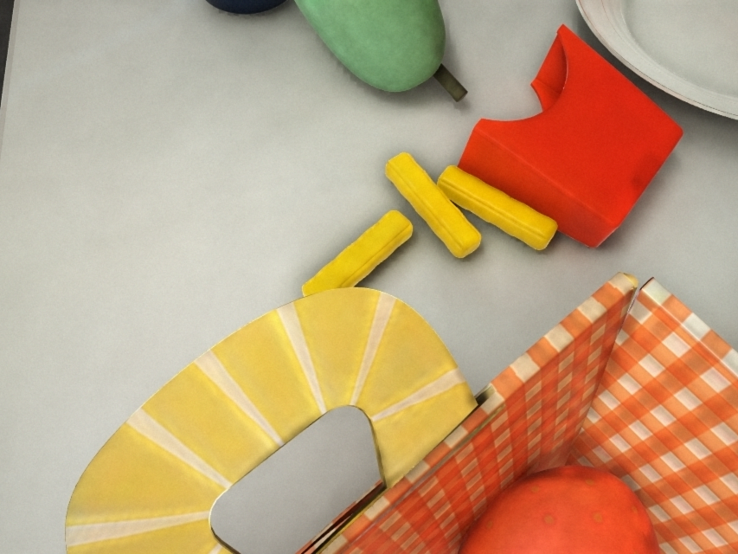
the toy fry located at (537,226) observed depth: 0.25 metres.
farther object (point (490,406) | point (305,49)): Point (305,49).
point (155,75) camera range: 0.30 metres.
nearest to cam (point (574,20)|point (489,357)): Point (489,357).
distance between point (489,357) and the toy fry located at (537,226): 0.06 metres.
depth at point (419,406): 0.12 metres.
Euclidean distance point (155,75) to point (305,49): 0.07 metres.
point (100,407)–point (490,406) distance: 0.16 metres.
